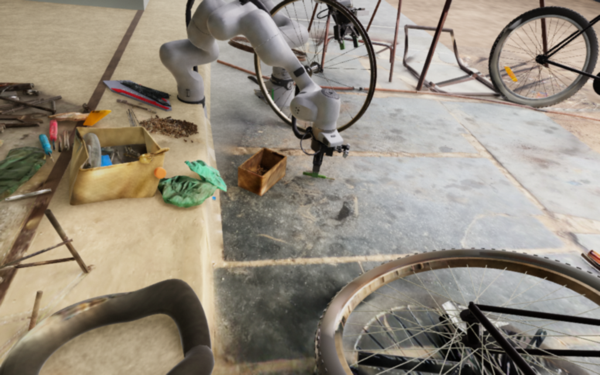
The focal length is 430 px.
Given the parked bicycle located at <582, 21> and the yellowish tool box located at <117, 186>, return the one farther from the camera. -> The parked bicycle is farther.
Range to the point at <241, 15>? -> Roughly 1.47 m.
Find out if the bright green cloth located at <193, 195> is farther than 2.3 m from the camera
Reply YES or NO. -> NO
